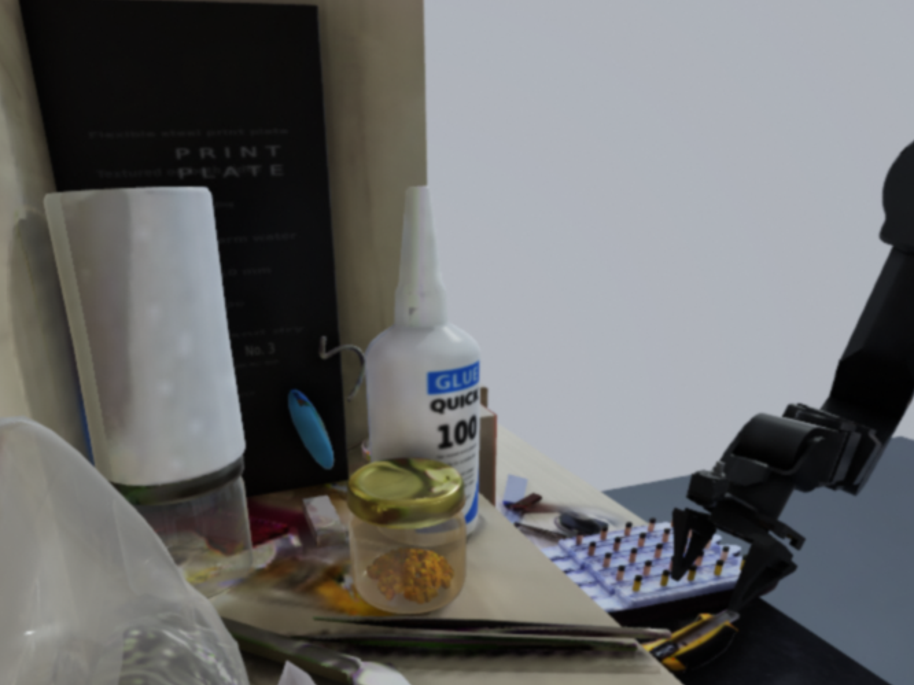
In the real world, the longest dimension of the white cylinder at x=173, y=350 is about 3.8in.
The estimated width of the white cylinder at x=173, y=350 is 2.1in.
